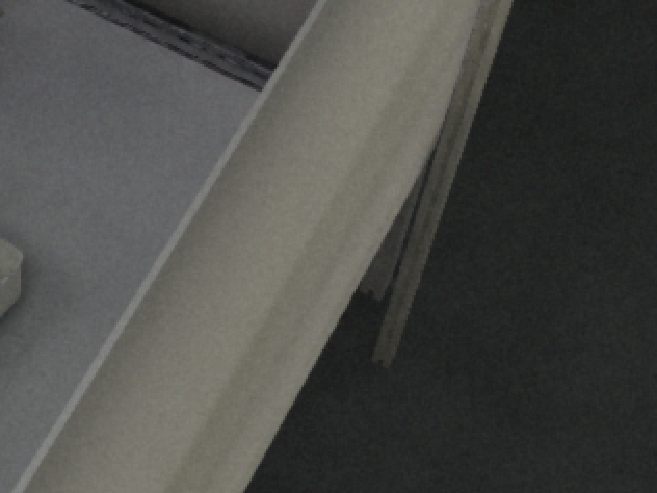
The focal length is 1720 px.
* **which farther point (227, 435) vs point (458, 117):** Point (458, 117).
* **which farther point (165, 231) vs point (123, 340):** Point (165, 231).
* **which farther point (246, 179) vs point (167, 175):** Point (167, 175).
